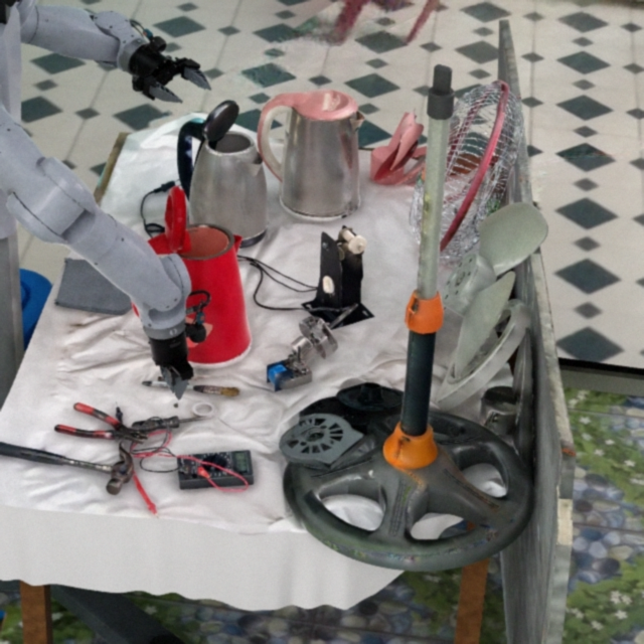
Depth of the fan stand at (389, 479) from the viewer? ~3.15 meters
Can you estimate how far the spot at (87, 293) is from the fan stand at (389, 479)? ~0.84 meters
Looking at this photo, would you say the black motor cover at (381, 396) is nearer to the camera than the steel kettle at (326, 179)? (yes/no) Yes
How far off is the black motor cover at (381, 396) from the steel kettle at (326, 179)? ~0.69 meters
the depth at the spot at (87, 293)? ~3.68 meters
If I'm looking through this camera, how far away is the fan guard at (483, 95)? ~3.89 meters
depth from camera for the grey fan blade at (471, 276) ~3.43 meters
